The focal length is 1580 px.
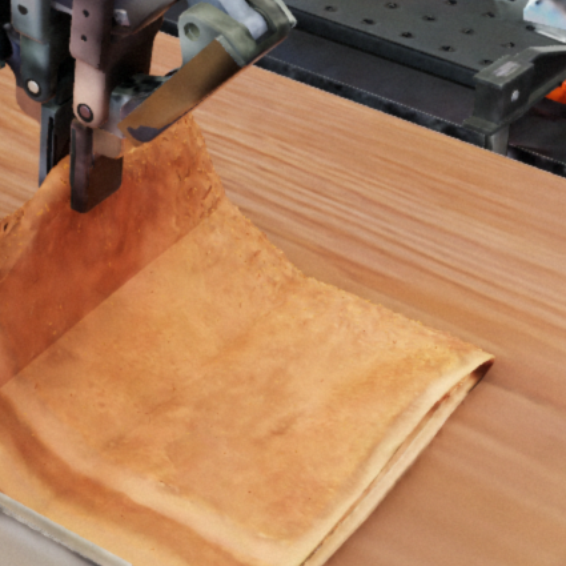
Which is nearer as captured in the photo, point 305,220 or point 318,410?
point 318,410

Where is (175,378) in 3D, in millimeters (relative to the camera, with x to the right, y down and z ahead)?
(-38, 34, 561)

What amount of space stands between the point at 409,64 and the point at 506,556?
0.413 m

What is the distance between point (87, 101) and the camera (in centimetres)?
49.7

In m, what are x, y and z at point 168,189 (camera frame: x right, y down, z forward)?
(-0.043, -0.035, 0.589)

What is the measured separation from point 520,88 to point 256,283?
0.232 m

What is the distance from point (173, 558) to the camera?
1.614ft

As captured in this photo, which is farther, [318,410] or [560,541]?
[318,410]

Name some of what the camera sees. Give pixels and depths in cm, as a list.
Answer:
- orange folded towel [55,328]: 54.3 cm
- clamp [536,81]: 79.8 cm

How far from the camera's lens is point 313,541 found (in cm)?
50.2

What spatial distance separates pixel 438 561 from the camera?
0.507 meters

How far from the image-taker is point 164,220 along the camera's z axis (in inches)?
23.13

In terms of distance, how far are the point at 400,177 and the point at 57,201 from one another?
0.207 metres

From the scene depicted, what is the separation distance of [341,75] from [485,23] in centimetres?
9.4

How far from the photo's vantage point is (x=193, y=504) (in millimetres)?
513

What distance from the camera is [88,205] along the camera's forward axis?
20.91 inches

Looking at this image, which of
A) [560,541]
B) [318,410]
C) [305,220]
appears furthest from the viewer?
[305,220]

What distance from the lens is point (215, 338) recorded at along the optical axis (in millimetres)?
579
